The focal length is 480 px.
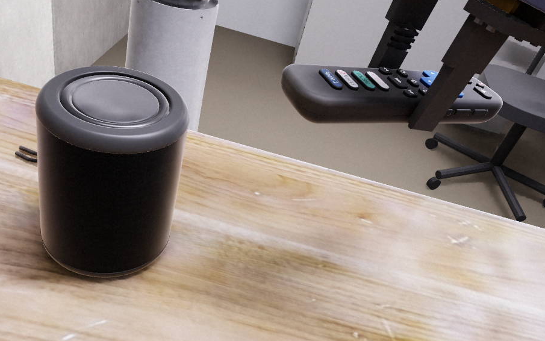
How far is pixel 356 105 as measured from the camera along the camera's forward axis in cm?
23.9

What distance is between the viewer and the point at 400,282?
0.347 m

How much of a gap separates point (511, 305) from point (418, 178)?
1873 mm

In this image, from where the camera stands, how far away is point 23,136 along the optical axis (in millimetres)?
371

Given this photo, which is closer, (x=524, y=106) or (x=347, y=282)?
(x=347, y=282)

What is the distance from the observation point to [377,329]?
1.012 feet

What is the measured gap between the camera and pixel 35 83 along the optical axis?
5.842 ft

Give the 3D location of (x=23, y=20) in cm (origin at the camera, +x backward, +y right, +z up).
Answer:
(-160.1, -83.1, 50.2)

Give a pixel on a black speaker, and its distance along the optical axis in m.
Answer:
(121, 152), 0.232 m

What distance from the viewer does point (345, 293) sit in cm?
32.6

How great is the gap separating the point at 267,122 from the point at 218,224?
189.4 cm

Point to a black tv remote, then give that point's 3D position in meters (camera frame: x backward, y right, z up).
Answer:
(346,90), at (-0.244, 0.037, 0.041)

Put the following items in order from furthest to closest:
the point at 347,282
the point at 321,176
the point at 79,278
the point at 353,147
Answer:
1. the point at 353,147
2. the point at 321,176
3. the point at 347,282
4. the point at 79,278

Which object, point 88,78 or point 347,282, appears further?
point 347,282

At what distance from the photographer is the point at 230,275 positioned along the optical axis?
313 mm

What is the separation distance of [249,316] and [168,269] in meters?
0.059

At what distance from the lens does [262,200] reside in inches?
15.07

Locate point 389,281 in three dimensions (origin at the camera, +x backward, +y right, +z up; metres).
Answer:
(-0.346, 0.084, -0.080)

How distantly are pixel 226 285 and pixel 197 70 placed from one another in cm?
69.8
